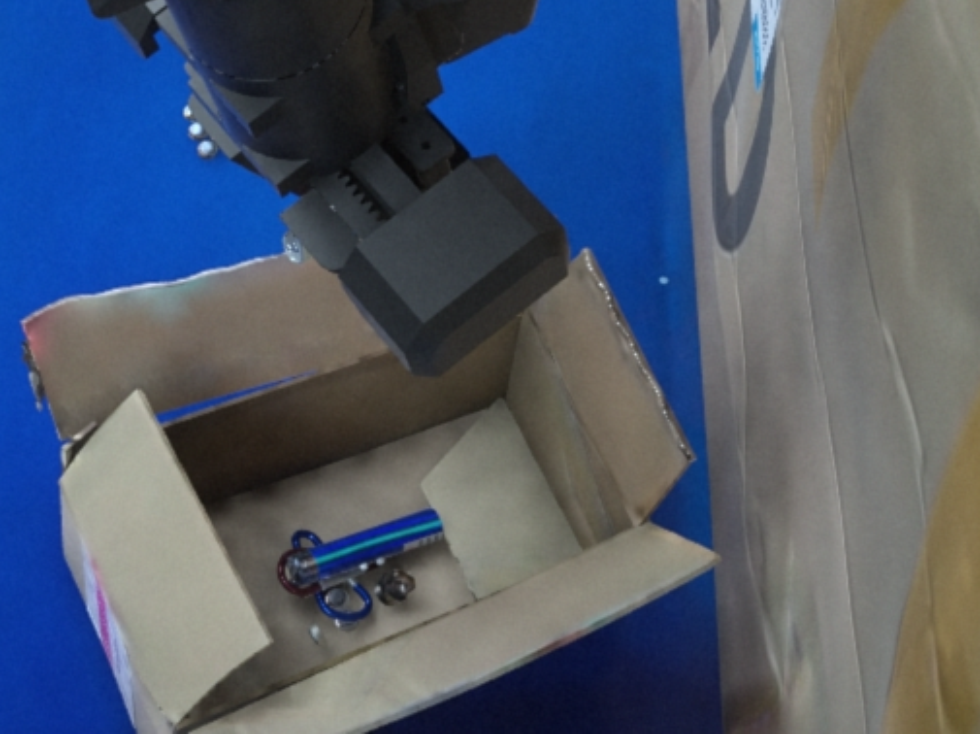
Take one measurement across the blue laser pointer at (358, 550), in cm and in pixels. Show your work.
Physical size ≈ 6.4 cm
Endpoints: (290, 574), (442, 522)
Size in the image = √((442 - 290)² + (574 - 522)²) = 161 px
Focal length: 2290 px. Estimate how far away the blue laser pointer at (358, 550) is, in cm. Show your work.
Distance = focal length × physical size / size in the image = 2290 × 6.4 / 161 = 91.0 cm
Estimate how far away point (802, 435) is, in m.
0.779
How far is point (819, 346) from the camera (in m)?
0.749
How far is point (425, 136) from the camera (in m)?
0.711
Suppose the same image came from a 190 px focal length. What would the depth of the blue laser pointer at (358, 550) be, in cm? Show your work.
Distance = focal length × physical size / size in the image = 190 × 6.4 / 161 = 7.6 cm
